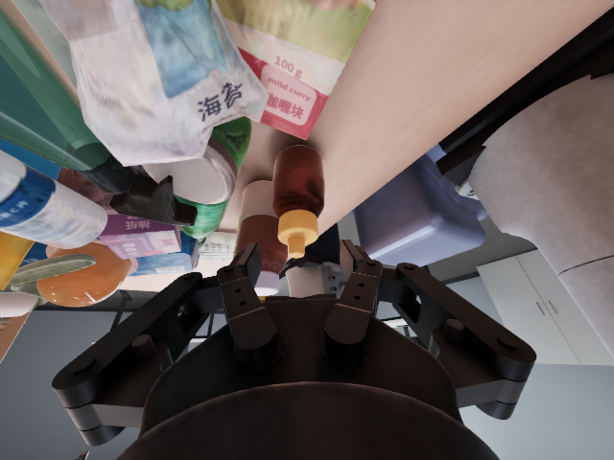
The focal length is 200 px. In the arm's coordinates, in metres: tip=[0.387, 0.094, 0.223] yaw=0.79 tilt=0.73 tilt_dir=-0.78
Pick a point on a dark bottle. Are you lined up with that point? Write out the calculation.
Dark bottle: pixel (301, 182)
Spot straight below the gripper: (296, 137)
Error right in the picture ≈ 0.004 m
Error up in the picture ≈ -0.006 m
Picture right, in the arm's axes = (cos(yaw), sin(yaw)) = (cos(0.79), sin(0.79)) = (0.704, 0.710)
Picture up, in the arm's axes = (-sin(yaw), cos(yaw)) = (-0.710, 0.704)
Move = error right × picture right + error up × picture up = 0.004 × (0.704, 0.710) + (-0.006) × (-0.710, 0.704) = (0.007, -0.001) m
Goal = tip + move = (0.387, 0.094) + (0.007, -0.001) = (0.394, 0.093) m
Distance to move = √(0.007² + (-0.001)²) = 0.007 m
Lined up (within 0.02 m)? 0.007 < 0.02, so yes
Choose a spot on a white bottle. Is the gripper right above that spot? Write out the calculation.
White bottle: pixel (44, 206)
Spot straight below the gripper: (296, 137)
Error right in the picture ≈ -0.180 m
Error up in the picture ≈ 0.027 m, ignoring height (the point only appears below the landing spot because of the viewpoint)
Picture right, in the arm's axes = (cos(yaw), sin(yaw)) = (cos(0.79), sin(0.79)) = (0.704, 0.710)
Picture up, in the arm's axes = (-sin(yaw), cos(yaw)) = (-0.710, 0.704)
Move = error right × picture right + error up × picture up = -0.180 × (0.704, 0.710) + 0.027 × (-0.710, 0.704) = (-0.146, -0.109) m
Goal = tip + move = (0.387, 0.094) + (-0.146, -0.109) = (0.241, -0.015) m
Distance to move = √((-0.146)² + (-0.109)²) = 0.182 m
Lined up (within 0.02 m)? 0.182 ≥ 0.02, so no
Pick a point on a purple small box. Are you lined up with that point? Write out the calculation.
Purple small box: pixel (133, 243)
Spot straight below the gripper: (296, 137)
Error right in the picture ≈ -0.178 m
Error up in the picture ≈ -0.052 m
Picture right, in the arm's axes = (cos(yaw), sin(yaw)) = (cos(0.79), sin(0.79)) = (0.704, 0.710)
Picture up, in the arm's axes = (-sin(yaw), cos(yaw)) = (-0.710, 0.704)
Move = error right × picture right + error up × picture up = -0.178 × (0.704, 0.710) + (-0.052) × (-0.710, 0.704) = (-0.088, -0.163) m
Goal = tip + move = (0.387, 0.094) + (-0.088, -0.163) = (0.299, -0.069) m
Distance to move = √((-0.088)² + (-0.163)²) = 0.185 m
Lined up (within 0.02 m)? 0.185 ≥ 0.02, so no
